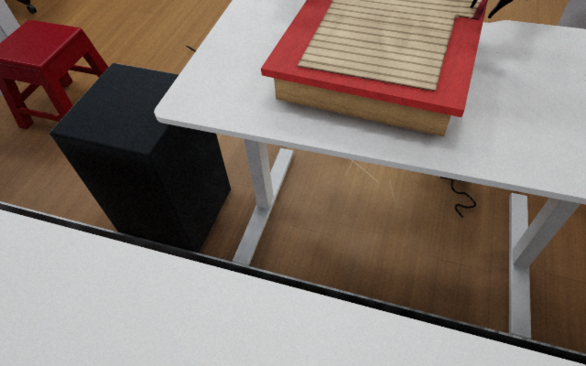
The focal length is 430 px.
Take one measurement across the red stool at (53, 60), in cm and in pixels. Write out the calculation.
True size: about 49.1 cm
Endpoints: (6, 101), (86, 34)
Size in pixels = sqrt((86 - 6)^2 + (101 - 34)^2) = 104 px
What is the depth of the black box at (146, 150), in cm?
151.1
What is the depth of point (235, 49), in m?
1.19
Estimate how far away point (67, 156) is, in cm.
133.4
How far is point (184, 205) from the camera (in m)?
1.45
